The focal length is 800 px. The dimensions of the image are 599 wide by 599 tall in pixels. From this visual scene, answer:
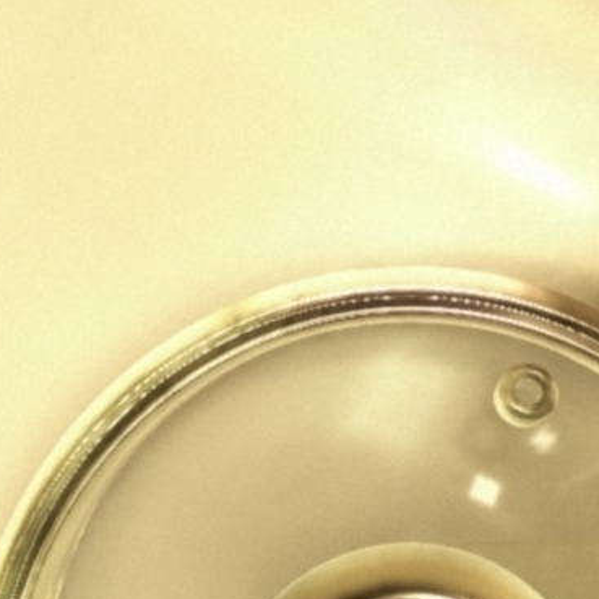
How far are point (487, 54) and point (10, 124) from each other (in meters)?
0.094

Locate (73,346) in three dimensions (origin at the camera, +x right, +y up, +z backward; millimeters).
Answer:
(-43, -10, -164)

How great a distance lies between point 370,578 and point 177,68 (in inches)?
4.21

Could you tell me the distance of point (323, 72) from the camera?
0.165m

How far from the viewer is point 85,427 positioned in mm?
144

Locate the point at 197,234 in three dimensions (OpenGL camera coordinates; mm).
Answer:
(-19, 12, -165)

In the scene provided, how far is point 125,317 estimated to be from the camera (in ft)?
0.537

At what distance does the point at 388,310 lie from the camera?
14.1cm

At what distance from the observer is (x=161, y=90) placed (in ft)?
0.554

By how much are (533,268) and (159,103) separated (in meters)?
0.081

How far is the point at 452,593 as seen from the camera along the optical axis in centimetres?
11.4

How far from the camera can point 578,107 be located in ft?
0.505

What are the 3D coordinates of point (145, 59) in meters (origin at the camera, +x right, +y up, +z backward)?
(-0.029, 0.047, -0.170)

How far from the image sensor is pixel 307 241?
0.532 ft

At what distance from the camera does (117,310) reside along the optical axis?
16.4 cm
